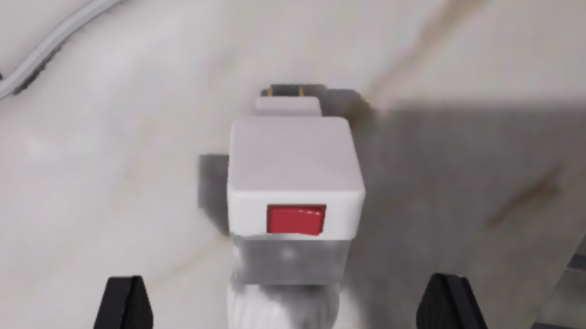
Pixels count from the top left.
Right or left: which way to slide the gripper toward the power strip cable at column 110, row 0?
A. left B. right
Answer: A.
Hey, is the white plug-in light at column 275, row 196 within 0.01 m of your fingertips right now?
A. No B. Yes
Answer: A.
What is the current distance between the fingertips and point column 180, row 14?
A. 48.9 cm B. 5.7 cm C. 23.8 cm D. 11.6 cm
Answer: D.
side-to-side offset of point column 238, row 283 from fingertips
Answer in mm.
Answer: 16 mm left
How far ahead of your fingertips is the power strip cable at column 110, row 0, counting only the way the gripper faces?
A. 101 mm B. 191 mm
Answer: A.
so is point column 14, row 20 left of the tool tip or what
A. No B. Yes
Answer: B.
